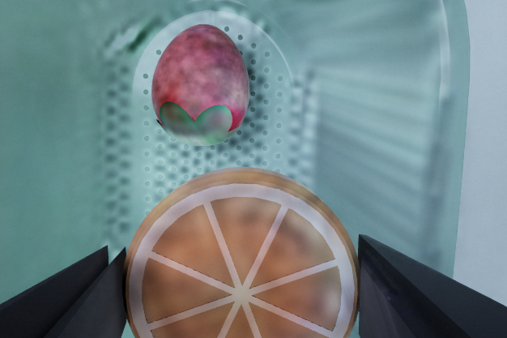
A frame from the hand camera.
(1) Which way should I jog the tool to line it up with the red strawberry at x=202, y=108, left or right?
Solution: left
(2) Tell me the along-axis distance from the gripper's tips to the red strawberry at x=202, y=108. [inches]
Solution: 3
